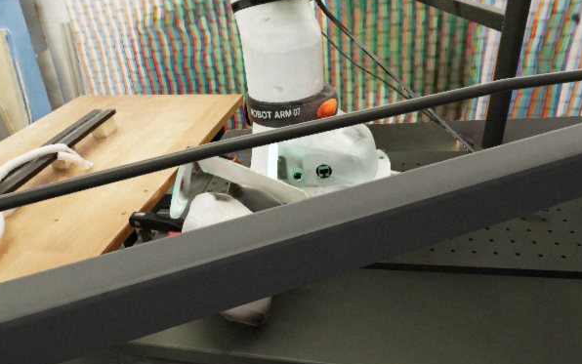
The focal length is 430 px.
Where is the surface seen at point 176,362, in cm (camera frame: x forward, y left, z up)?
(49.7, 13.7, -21.5)

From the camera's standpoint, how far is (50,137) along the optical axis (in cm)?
115.1

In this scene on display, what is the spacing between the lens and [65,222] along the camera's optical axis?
0.784m

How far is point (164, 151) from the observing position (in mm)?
1012

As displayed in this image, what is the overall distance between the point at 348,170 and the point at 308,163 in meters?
0.058

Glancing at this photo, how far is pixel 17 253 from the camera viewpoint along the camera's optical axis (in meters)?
0.712

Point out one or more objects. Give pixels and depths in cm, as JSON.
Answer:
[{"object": "black grooved rail", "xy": [104, 127], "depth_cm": 110.0}]

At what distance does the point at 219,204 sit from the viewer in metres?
0.455

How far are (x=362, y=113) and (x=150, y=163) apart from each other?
7.5cm

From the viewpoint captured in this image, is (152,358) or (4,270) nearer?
(152,358)

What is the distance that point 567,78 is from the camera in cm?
18.3

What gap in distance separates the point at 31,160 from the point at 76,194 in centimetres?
14.0

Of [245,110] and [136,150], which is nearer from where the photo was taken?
[245,110]

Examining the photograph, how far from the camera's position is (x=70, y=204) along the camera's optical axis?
83.8 cm

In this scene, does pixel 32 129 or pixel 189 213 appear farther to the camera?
pixel 32 129

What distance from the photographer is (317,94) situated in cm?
60.0

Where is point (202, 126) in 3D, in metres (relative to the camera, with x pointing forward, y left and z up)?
(1.127, 0.235, 0.148)

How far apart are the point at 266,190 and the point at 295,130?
0.345 metres
